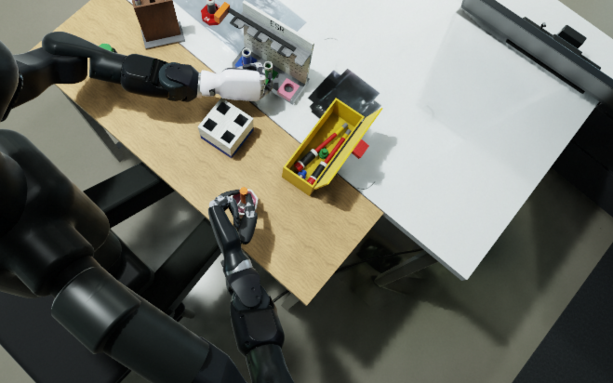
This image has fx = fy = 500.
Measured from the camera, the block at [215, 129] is 1115 millimetres away.
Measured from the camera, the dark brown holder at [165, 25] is 1187 millimetres away.
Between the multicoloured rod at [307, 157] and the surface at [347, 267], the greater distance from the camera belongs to the surface at [347, 267].
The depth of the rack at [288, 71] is 1208 millimetres.
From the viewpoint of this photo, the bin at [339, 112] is 1198 millimetres away.
